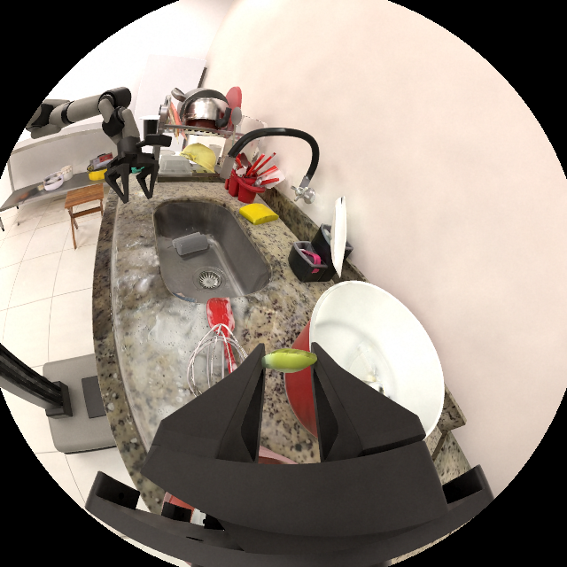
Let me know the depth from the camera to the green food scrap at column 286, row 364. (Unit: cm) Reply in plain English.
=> It's 8.9 centimetres away.
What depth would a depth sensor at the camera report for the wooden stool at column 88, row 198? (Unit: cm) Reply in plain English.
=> The wooden stool at column 88, row 198 sits about 105.0 centimetres away.
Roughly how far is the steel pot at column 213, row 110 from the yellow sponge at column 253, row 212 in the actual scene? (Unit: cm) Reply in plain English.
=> Somewhere around 41.9 centimetres.
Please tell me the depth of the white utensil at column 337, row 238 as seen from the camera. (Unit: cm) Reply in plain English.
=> Roughly 46.8 centimetres from the viewpoint.
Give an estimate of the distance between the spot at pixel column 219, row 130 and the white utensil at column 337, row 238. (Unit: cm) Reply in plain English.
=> Around 58.8 centimetres.
